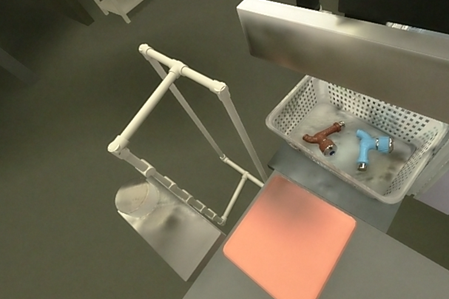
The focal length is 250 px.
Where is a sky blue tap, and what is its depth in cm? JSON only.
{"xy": [379, 143], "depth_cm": 57.9}
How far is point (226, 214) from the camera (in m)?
1.382
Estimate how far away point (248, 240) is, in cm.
42.8
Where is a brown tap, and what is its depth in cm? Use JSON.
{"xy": [325, 146], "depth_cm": 60.2}
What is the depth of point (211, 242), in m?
0.549
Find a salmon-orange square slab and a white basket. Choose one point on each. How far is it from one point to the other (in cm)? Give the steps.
Salmon-orange square slab: at (287, 252), depth: about 40.5 cm
White basket: at (386, 172), depth: about 57.9 cm
Difference across the image: about 27.4 cm
Depth difference = 57.9 - 40.5 = 17.4 cm
Straight-line distance = sqrt(difference across the image^2 + depth difference^2) = sqrt(27.4^2 + 17.4^2) = 32.5 cm
